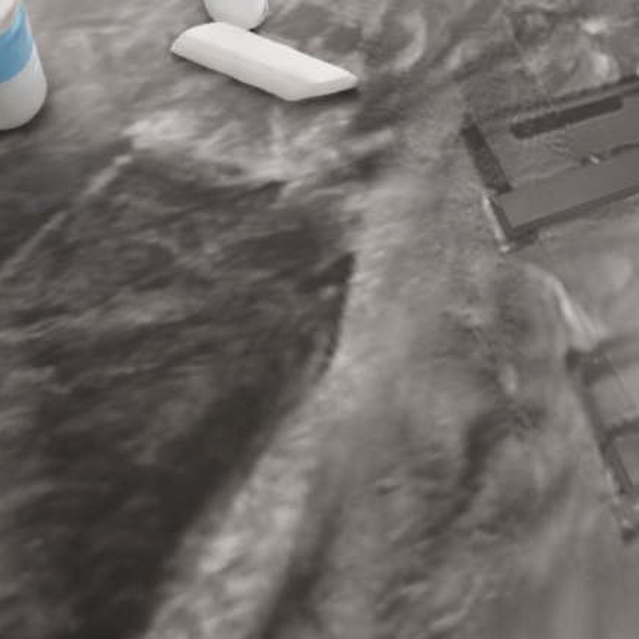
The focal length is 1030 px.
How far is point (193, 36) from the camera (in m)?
0.961
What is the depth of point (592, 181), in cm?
100.8
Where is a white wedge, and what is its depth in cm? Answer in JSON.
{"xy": [240, 49], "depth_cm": 96.0}
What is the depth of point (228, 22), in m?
0.984
